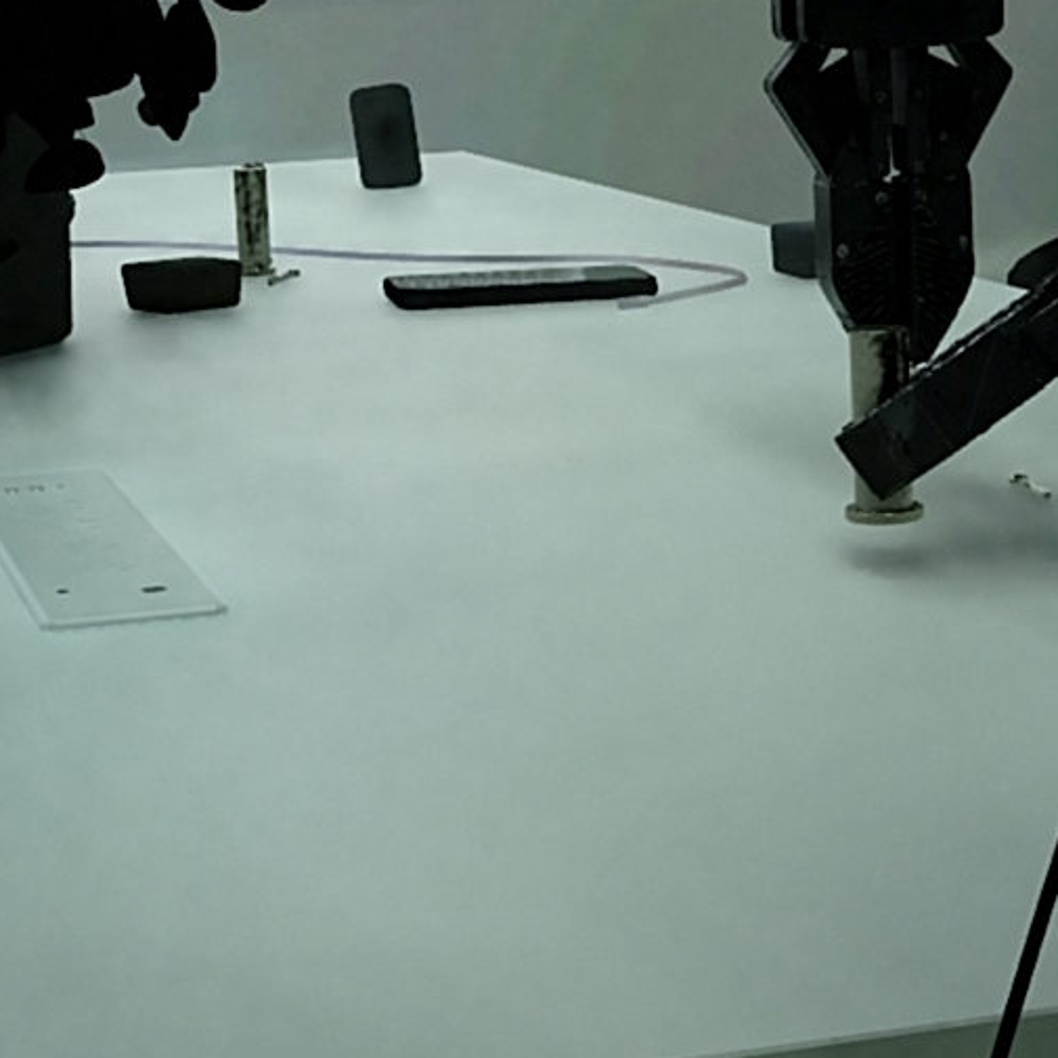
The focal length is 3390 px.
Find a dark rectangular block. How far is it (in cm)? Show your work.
Position in the image: (172, 281)
Opposite edges: (126, 290), (240, 279)
Size in the image = √((240 − 126)² + (290 − 279)²) = 115 px
Real size ≈ 6.5 cm
Depth = focal length × real size / size in the image = 3390 × 6.5 / 115 = 191.6 cm
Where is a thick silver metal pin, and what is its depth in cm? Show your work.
Position in the image: (870, 369)
Opposite edges: (850, 373), (908, 373)
Size in the image = 908 − 850 = 58 px
Real size ≈ 1.9 cm
Depth = focal length × real size / size in the image = 3390 × 1.9 / 58 = 111.1 cm
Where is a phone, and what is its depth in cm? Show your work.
Position in the image: (474, 288)
Opposite edges: (385, 293), (657, 280)
Size in the image = √((657 − 385)² + (293 − 280)²) = 272 px
Real size ≈ 15.1 cm
Depth = focal length × real size / size in the image = 3390 × 15.1 / 272 = 188.2 cm
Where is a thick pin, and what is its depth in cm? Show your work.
Position in the image: (252, 202)
Opposite edges: (247, 167), (258, 276)
Size in the image = √((258 − 247)² + (276 − 167)²) = 110 px
Real size ≈ 6.6 cm
Depth = focal length × real size / size in the image = 3390 × 6.6 / 110 = 203.4 cm
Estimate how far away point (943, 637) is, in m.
1.01
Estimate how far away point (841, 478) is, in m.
1.29
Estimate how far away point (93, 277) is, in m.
2.10
